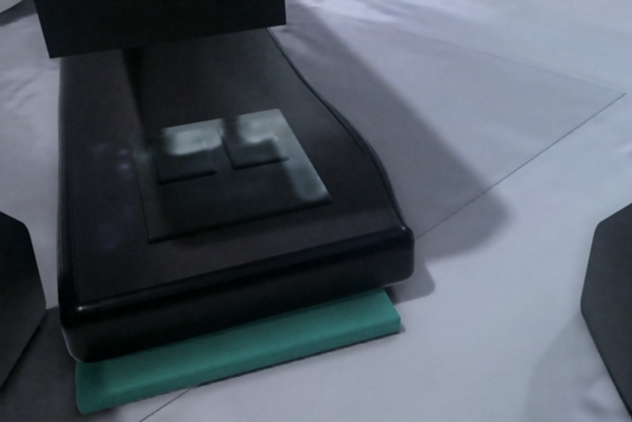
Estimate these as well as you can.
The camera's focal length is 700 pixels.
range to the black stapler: 8.5 cm.
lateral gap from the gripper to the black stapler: Left by 1.3 cm.
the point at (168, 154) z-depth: 9.2 cm.
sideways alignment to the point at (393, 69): Right by 1.4 cm.
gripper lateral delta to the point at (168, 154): Left by 1.9 cm.
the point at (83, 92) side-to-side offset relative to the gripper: Left by 3.7 cm.
